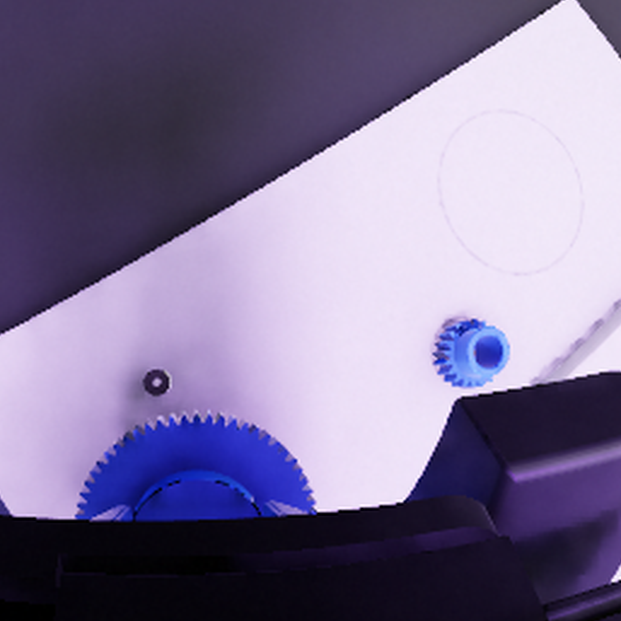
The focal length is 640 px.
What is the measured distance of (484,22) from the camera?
0.802 ft

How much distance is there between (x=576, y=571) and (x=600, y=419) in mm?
17

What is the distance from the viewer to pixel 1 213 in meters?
0.200

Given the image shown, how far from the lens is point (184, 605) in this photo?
0.036 m

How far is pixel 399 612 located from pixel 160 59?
0.219 meters

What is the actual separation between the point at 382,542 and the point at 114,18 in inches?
8.88

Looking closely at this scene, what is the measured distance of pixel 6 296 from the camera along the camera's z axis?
7.81 inches

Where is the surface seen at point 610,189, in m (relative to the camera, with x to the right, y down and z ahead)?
(0.122, -0.041, 0.238)

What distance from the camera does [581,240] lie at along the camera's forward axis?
0.763 ft

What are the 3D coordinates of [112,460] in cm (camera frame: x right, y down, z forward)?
(-4.8, 4.0, 15.6)

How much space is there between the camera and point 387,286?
8.51 inches

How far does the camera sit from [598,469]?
0.160ft

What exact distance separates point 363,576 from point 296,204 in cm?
18.2

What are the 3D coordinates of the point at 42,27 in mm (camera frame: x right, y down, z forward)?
(-99, -104, 207)

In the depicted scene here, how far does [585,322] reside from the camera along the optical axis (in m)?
0.229

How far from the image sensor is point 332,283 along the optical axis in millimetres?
213
